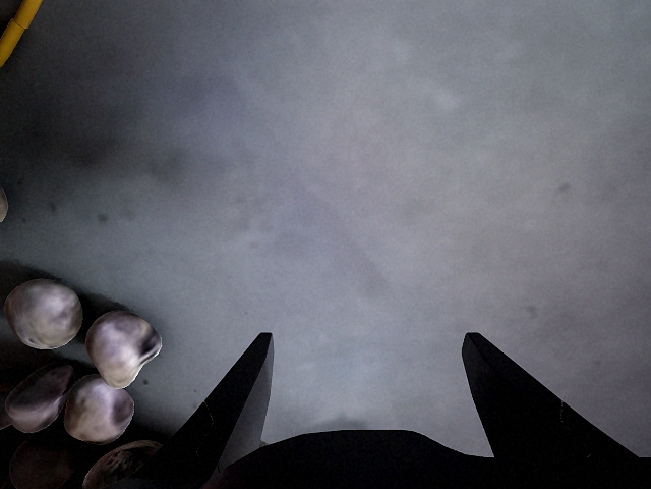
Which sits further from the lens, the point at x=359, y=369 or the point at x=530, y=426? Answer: point at x=359, y=369
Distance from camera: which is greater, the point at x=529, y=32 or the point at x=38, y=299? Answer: point at x=38, y=299
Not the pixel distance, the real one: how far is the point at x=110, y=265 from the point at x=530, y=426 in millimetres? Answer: 218
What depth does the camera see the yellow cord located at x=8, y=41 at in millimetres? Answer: 175
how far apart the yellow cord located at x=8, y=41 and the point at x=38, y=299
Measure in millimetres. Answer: 128
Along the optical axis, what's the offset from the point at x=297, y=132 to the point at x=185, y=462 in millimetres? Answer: -108
